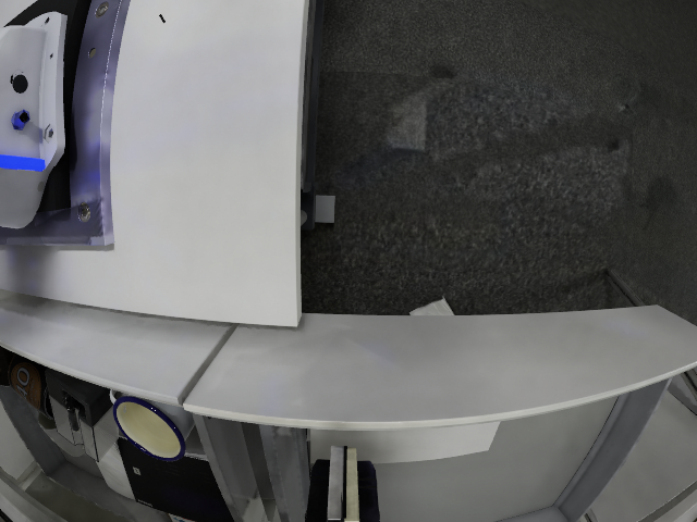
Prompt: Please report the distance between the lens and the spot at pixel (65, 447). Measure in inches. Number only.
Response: 12.3

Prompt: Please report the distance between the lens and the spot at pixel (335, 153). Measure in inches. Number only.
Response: 36.4

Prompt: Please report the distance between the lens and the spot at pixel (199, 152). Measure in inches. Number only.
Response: 8.5

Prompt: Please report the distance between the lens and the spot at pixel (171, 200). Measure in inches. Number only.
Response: 8.8

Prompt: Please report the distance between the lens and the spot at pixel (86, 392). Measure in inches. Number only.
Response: 10.7

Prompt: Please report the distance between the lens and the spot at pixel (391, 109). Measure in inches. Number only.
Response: 34.9

